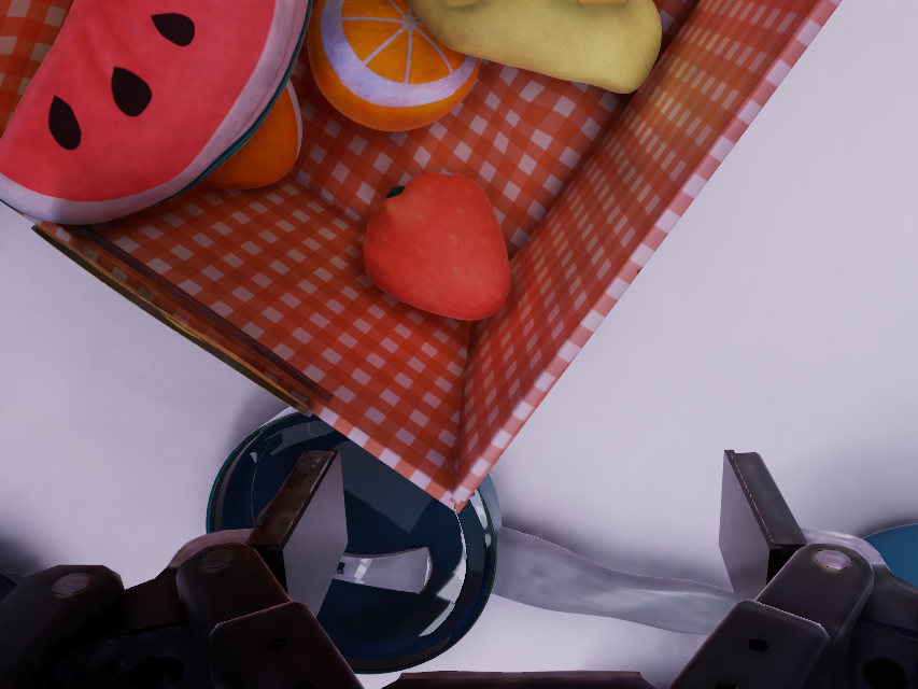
The TCP reaches the strawberry near (433, 254) after a tool-frame translation of 32 millimetres left, 26 millimetres up and 95 millimetres forward.
The TCP reaches point (871, 273) after a tool-frame translation of 119 millimetres right, 10 millimetres up and 138 millimetres forward.
The TCP reaches point (32, 148) after a tool-frame translation of 128 millimetres left, 61 millimetres up and 60 millimetres forward.
